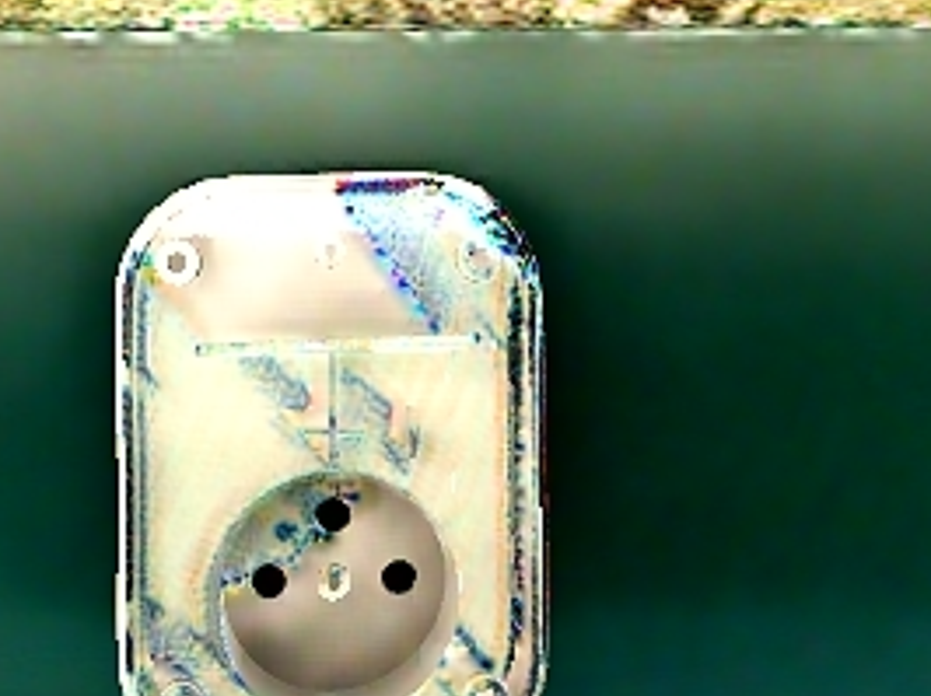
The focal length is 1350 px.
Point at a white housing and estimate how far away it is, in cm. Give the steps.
Location: (344, 316)
Edges: (119, 480), (545, 473)
Size in the image = √((545 - 119)² + (480 - 473)²) = 426 px
Real size ≈ 5.7 cm
Distance from the camera = focal length × real size / size in the image = 1350 × 5.7 / 426 = 18.1 cm
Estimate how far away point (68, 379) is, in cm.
19.6
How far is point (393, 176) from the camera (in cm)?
18.1
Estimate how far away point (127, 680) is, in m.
0.179
